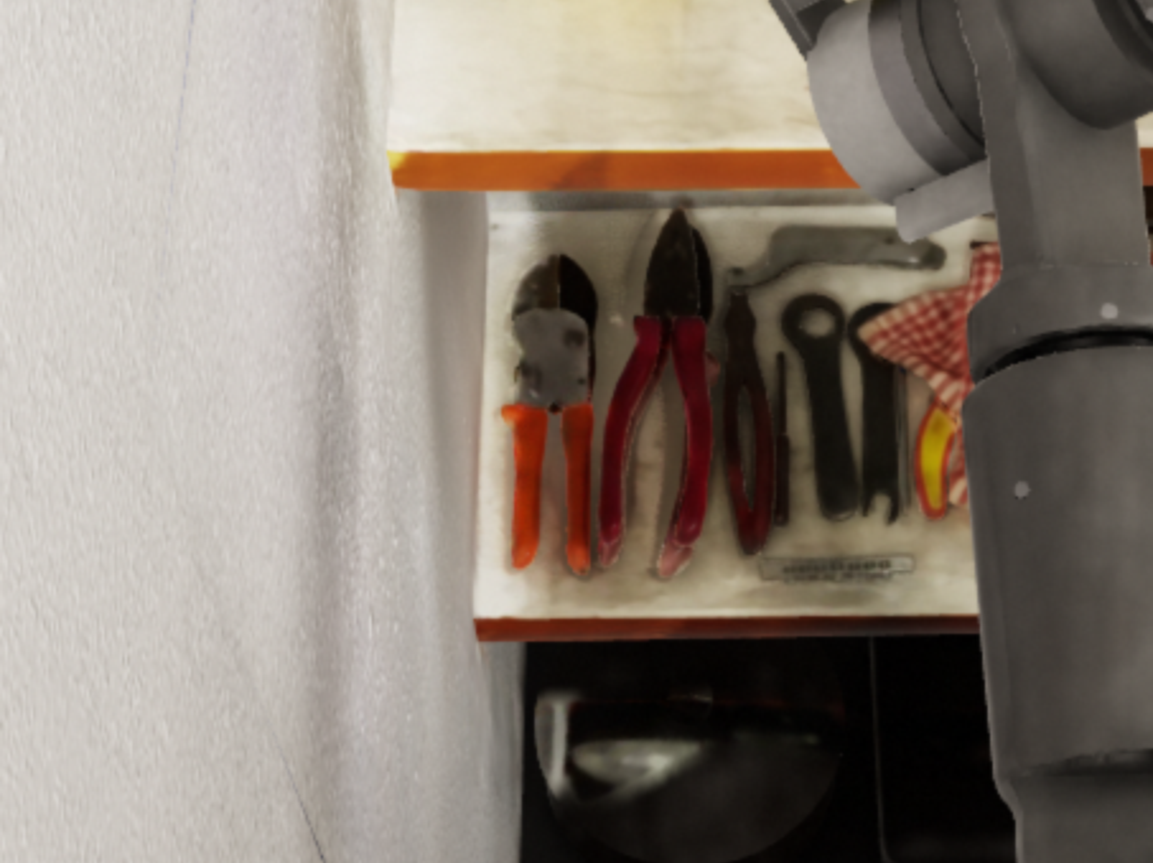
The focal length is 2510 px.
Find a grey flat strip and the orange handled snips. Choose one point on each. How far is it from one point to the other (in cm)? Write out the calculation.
Grey flat strip: at (897, 566), depth ≈ 137.7 cm
Orange handled snips: at (540, 372), depth ≈ 143.5 cm
Gap in the image plane ≈ 22.6 cm
Depth gap = 143.5 - 137.7 = 5.8 cm
Total distance = √(gap in the image plane² + depth gap²) = √(22.6² + 5.8²) = 23.3 cm
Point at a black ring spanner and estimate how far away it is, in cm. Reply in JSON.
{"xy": [843, 490], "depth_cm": 140.0}
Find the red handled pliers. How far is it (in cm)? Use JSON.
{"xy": [670, 266], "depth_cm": 143.5}
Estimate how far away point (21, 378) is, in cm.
49.2
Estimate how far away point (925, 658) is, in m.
1.658
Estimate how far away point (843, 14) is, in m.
0.850
